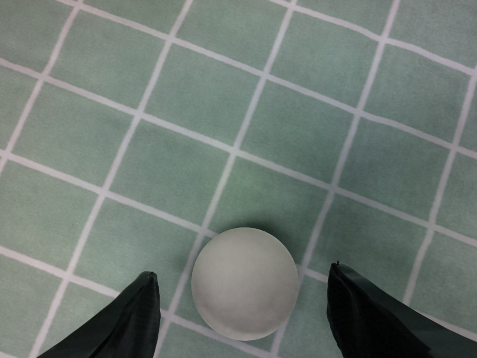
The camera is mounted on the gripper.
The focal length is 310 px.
Determine the lateral and vertical displacement of the end effector required to align it with pixel <12, 76> in the gripper's frame. [cm] left: 10.7, up: 7.6
Question for the scene: gripper goes 2 cm ahead in its facing direction — is pixel <176, 117> still beyond it? (Y/N) Y
Along the gripper's forward direction, how far do the fingertips have left to pixel <451, 144>, in cm? Digits only. 4.3
If the gripper were to line up with pixel <176, 117>, would it shift left or right? left
Question for the scene: gripper goes 3 cm ahead in its facing direction — is pixel <12, 76> still beyond it? (Y/N) Y
left or right of the gripper, pixel <451, 144>? right
